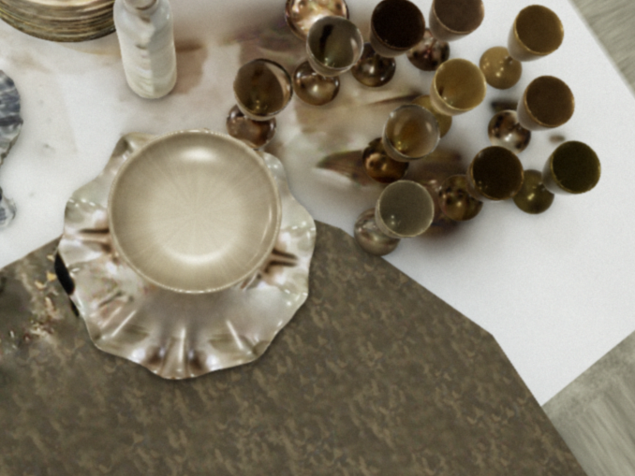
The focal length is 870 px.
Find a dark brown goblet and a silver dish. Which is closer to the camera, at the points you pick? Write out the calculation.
Dark brown goblet: pixel (265, 89), depth ~ 138.7 cm
Silver dish: pixel (171, 245), depth ~ 112.2 cm
Comparison: 112.2 < 138.7
Answer: silver dish
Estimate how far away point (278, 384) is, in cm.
140.4
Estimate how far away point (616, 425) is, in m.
1.552
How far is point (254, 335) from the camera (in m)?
1.389
